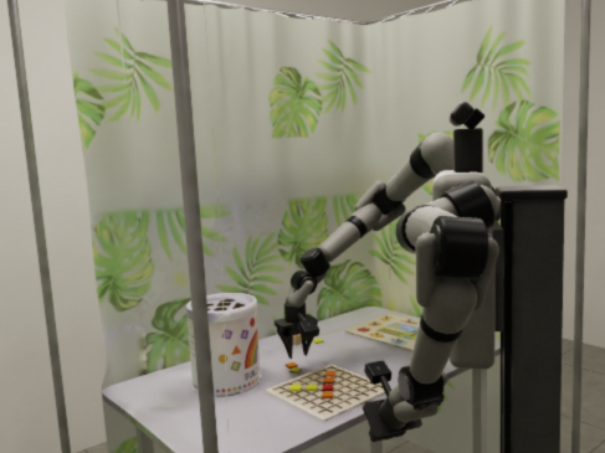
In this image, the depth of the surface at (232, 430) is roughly 1.24 metres.
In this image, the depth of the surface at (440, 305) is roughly 0.79 metres.
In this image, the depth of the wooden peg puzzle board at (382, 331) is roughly 1.79 metres.
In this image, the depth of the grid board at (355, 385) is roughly 1.42 metres.
